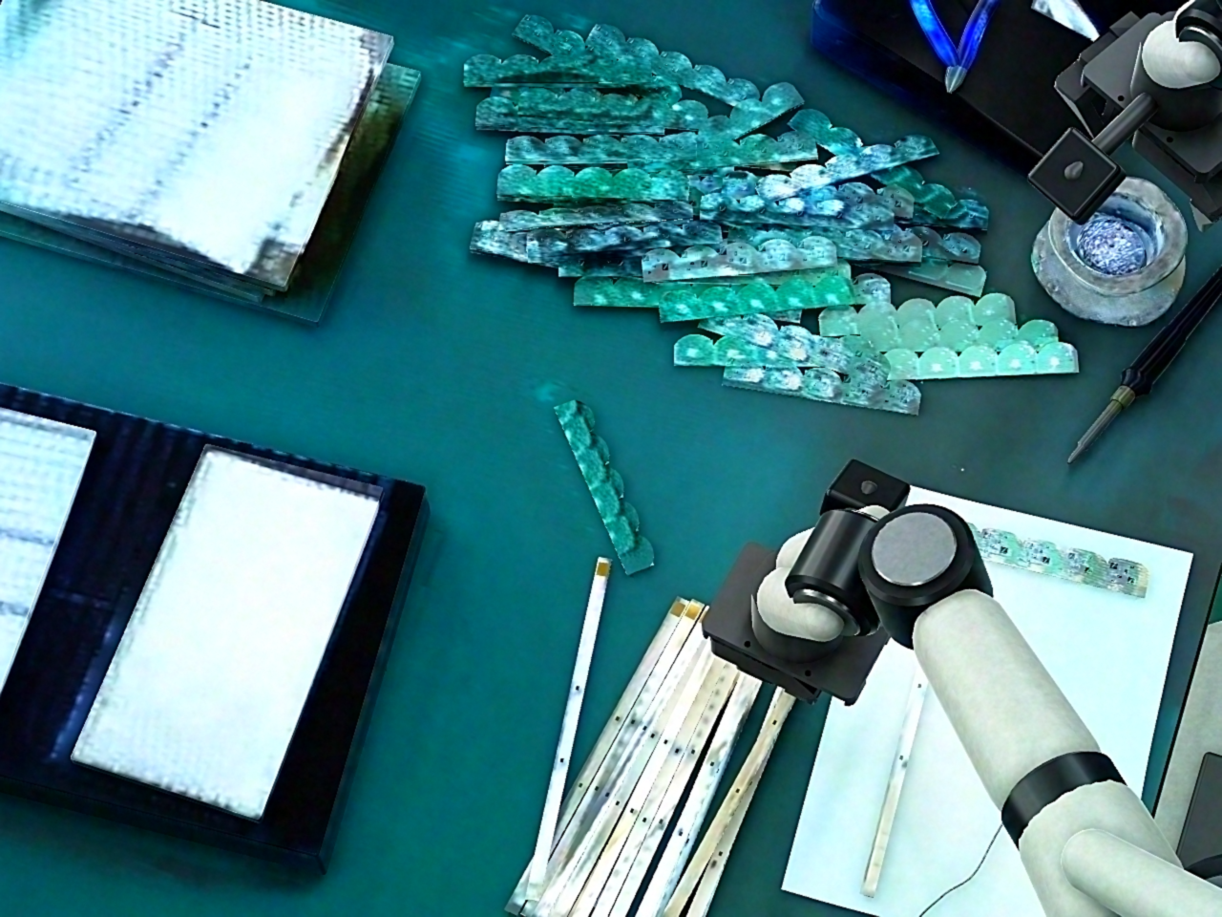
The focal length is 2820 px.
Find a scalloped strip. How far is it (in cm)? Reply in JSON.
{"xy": [768, 259], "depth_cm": 192.2}
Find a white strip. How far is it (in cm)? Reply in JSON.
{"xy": [682, 896], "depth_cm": 170.1}
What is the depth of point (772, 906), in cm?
174.5
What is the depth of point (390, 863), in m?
1.765
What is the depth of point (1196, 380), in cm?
189.2
